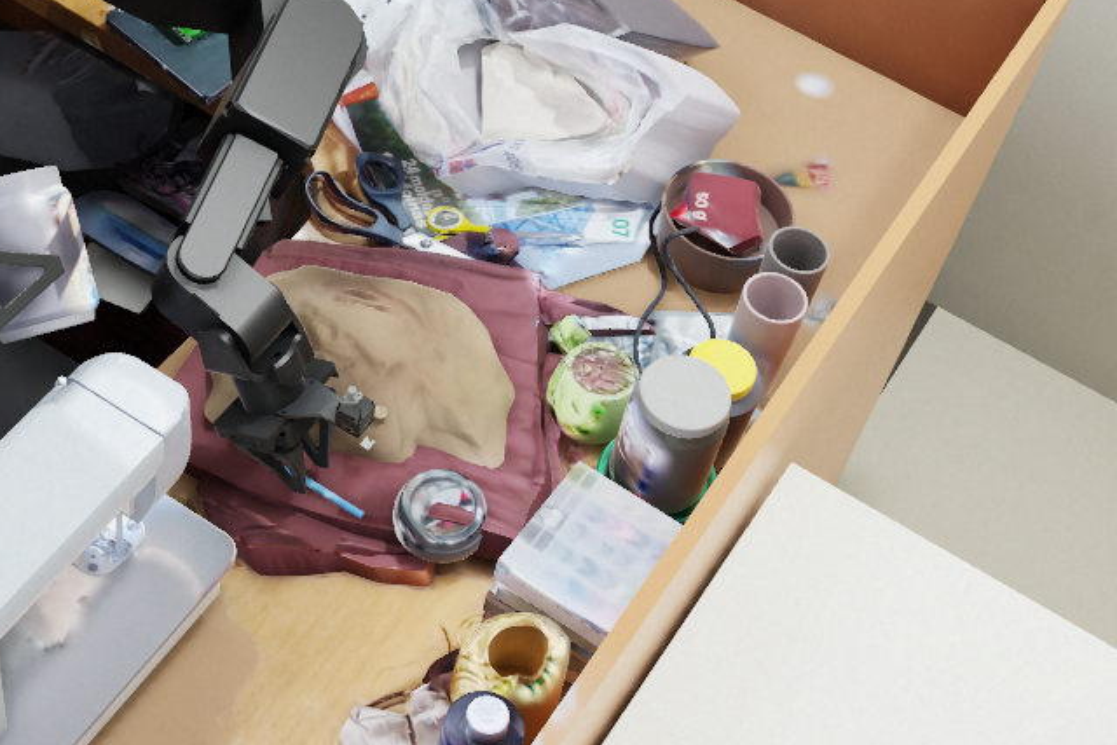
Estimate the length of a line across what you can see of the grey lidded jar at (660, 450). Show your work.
Physical span ≈ 8.8 cm
Edge pixels: (616, 436), (712, 467)
Apparent span = √((712 − 616)² + (467 − 436)²) = 101 px
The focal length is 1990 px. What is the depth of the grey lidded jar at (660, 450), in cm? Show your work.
Depth = focal length × physical span ÷ apparent span = 1990 × 8.8 ÷ 101 = 173.4 cm
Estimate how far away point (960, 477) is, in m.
2.82
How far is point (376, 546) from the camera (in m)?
1.76
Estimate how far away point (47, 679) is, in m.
1.58
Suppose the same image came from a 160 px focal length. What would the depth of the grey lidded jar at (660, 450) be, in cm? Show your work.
Depth = focal length × physical span ÷ apparent span = 160 × 8.8 ÷ 101 = 13.9 cm
